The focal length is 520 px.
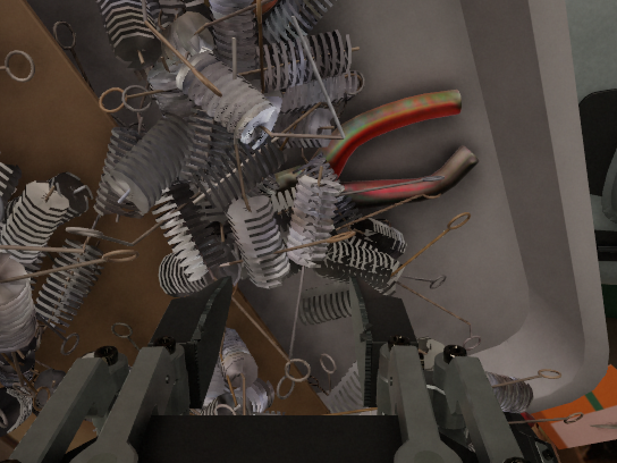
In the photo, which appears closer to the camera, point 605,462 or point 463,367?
point 463,367

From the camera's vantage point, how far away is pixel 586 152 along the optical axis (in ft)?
2.195

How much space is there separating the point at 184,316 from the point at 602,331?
0.278m

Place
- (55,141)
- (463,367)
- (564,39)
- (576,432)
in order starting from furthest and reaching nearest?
1. (576,432)
2. (55,141)
3. (564,39)
4. (463,367)

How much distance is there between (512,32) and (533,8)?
0.017 m

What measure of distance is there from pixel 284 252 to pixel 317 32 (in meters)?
0.112

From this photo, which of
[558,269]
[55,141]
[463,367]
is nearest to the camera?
[463,367]

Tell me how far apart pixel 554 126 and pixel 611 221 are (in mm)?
587

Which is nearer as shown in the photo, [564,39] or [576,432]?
[564,39]

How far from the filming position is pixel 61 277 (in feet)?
0.835

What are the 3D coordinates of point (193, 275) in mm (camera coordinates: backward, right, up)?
(-228, -51, -19)

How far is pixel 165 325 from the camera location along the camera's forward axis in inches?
5.56

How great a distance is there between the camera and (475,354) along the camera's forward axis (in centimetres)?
38.0

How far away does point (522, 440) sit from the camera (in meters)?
0.286

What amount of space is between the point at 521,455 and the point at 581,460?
4.786 feet

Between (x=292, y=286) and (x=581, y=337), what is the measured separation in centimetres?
18.8

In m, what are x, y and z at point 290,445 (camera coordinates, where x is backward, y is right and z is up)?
(-0.094, -0.003, -0.039)

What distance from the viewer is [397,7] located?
243 millimetres

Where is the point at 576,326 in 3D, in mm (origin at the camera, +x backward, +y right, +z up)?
(-322, 168, -59)

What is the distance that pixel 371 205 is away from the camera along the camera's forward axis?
0.291m

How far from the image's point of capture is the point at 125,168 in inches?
8.15

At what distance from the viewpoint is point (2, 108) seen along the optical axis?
0.775ft

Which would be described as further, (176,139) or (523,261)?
(523,261)
